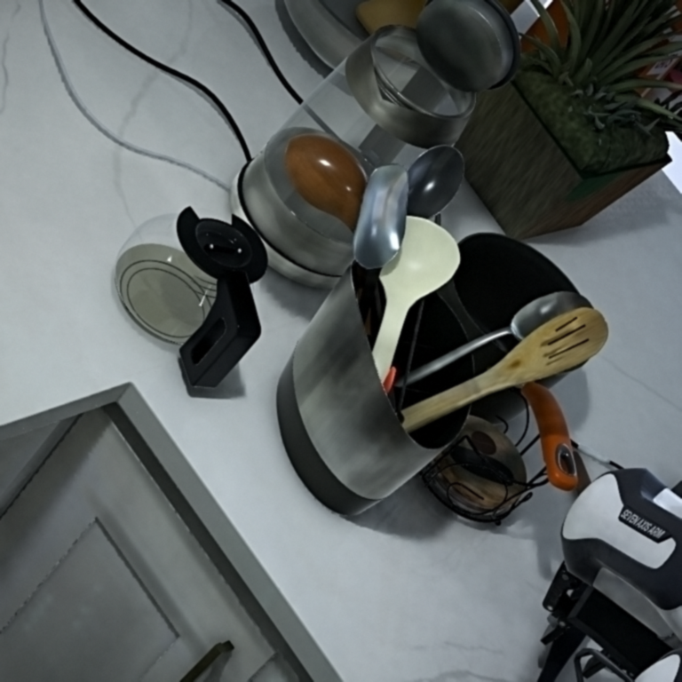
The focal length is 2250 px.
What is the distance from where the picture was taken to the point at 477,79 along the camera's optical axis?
2107mm

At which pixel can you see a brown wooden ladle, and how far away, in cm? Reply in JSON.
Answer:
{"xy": [311, 161], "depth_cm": 196.5}

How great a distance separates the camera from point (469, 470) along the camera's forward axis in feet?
6.871

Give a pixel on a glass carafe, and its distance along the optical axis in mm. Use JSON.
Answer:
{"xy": [154, 277], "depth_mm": 1988}

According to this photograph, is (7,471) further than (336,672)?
Yes

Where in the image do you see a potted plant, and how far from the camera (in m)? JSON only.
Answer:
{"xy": [538, 121], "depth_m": 2.346}

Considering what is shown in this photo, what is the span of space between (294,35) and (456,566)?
0.677m

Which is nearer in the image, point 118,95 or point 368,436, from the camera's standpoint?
point 368,436

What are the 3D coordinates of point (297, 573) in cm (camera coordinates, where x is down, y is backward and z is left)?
(20.2, -195.1, 3.8)

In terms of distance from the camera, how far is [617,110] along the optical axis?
7.768ft

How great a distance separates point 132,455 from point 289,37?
0.612 metres

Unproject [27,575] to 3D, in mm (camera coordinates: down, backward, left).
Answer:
(226, -2158, 301)

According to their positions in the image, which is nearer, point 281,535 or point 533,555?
point 281,535

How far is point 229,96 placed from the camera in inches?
91.21

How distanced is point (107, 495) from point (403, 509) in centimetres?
27.2

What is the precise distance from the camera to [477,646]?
2.015 meters

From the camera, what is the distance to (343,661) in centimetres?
191.7

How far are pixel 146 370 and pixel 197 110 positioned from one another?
375mm

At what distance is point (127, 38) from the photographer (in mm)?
2284

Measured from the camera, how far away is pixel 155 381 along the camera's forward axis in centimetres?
200.3

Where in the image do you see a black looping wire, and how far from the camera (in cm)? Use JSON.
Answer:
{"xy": [546, 480], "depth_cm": 207.6}
